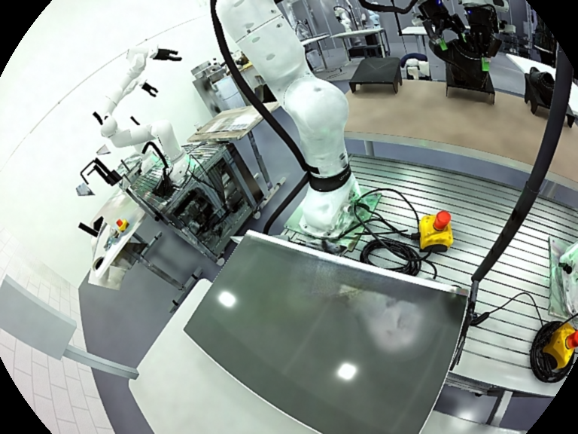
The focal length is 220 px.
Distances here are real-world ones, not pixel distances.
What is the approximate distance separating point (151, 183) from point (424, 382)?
190.1 cm

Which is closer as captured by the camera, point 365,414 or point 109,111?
point 365,414

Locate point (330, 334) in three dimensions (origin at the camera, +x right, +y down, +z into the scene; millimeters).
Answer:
(82, 235, 397)

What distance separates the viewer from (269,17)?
27.6 centimetres

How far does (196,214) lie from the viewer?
4.531ft

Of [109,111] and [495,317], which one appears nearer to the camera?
[495,317]

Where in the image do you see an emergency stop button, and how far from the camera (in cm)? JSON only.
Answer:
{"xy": [430, 236], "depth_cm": 44.7}

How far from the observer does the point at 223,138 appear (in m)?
1.327

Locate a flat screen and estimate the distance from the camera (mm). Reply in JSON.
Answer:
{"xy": [378, 360], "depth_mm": 328}

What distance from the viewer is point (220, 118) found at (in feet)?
5.567

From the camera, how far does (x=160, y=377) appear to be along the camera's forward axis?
0.497 m

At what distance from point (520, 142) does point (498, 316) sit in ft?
1.741

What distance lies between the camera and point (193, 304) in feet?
2.142

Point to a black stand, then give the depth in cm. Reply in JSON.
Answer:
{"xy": [384, 74], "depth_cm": 79.4}

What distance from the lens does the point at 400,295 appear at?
39.1 cm

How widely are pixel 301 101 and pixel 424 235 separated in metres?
0.406

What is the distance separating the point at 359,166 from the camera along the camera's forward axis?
30.76 inches

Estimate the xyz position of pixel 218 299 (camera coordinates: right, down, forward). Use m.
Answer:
(-0.189, 0.221, 0.546)

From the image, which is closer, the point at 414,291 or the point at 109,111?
the point at 414,291

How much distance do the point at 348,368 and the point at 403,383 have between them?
0.364ft
